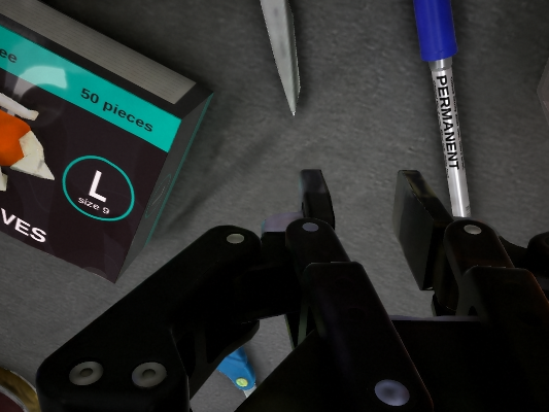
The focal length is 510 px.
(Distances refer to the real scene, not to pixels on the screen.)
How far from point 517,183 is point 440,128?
65 millimetres

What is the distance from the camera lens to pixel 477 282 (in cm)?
10.0

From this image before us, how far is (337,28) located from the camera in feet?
0.948

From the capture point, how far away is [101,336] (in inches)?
3.45

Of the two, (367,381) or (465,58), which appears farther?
(465,58)

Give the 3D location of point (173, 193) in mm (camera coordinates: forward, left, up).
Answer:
(360, 71, 9)

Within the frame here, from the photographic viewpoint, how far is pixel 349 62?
0.295 metres

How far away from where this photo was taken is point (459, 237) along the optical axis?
0.122 meters

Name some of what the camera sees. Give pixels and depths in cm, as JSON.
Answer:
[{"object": "marker", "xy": [453, 161], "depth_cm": 30.0}]

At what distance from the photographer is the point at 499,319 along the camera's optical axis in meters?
0.089

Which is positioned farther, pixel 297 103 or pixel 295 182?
pixel 295 182

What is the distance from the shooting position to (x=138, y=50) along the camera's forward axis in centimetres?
31.4

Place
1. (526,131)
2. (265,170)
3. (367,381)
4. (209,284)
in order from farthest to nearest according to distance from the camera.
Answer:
(265,170) → (526,131) → (209,284) → (367,381)

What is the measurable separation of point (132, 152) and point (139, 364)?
21.5cm

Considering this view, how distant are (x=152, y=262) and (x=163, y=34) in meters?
0.172

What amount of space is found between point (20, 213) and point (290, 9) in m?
0.203

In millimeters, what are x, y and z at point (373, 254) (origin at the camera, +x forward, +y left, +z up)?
(358, -69, -34)

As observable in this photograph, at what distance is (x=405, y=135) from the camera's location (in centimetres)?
31.2
